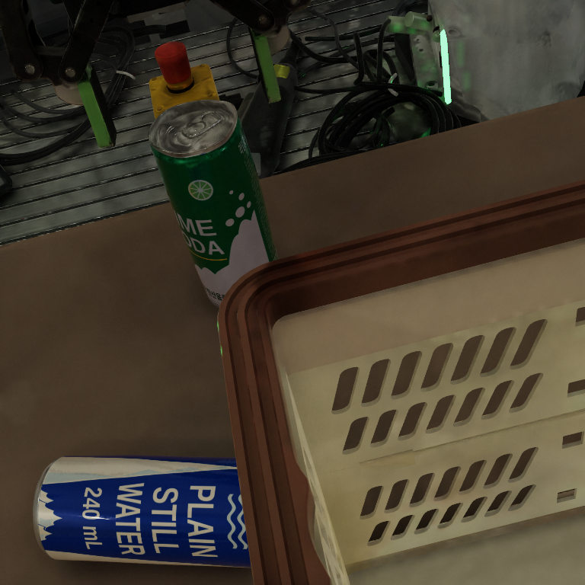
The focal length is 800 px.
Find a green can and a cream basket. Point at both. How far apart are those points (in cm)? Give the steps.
Green can: pixel (236, 241), depth ≈ 47.0 cm
Cream basket: pixel (420, 276), depth ≈ 24.1 cm
Gap in the image plane ≈ 7.6 cm
Depth gap = 47.0 - 24.1 = 22.9 cm
Straight-line distance = √(gap in the image plane² + depth gap²) = √(7.6² + 22.9²) = 24.1 cm
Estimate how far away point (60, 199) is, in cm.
87.4
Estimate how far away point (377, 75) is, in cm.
78.8
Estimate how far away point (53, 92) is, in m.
1.032
